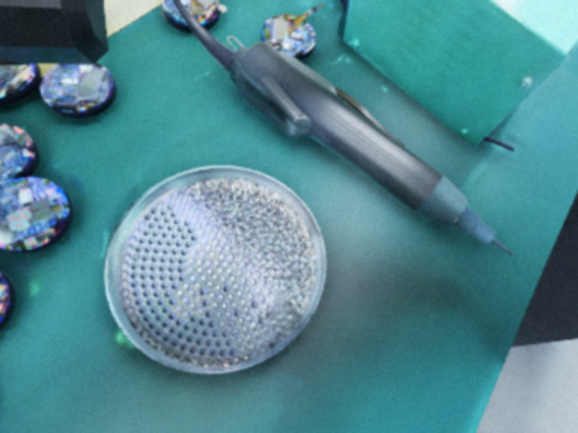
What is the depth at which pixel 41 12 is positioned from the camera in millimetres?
125

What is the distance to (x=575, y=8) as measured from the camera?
219 millimetres

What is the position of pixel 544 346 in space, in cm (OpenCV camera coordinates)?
(70.1, 35.8, 97.7)

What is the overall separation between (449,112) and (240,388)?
0.801 ft

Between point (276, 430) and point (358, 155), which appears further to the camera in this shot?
point (358, 155)

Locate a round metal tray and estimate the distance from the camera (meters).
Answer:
(220, 314), 0.213 meters

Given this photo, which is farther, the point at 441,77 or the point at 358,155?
the point at 441,77

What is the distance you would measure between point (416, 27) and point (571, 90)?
192mm

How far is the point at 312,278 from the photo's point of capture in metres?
0.224

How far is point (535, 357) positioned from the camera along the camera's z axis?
0.963m

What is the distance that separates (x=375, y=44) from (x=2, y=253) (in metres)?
0.289

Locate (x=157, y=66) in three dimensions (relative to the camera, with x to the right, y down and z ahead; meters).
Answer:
(-0.098, -0.113, 0.290)

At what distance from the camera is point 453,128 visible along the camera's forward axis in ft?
0.949

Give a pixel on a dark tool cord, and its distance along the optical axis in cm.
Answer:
(206, 38), 26.7 cm

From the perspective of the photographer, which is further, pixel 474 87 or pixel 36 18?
pixel 474 87

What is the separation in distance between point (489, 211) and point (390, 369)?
0.463 ft

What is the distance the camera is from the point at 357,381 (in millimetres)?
215

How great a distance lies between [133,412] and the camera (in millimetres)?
199

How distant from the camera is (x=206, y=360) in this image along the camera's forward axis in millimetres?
203
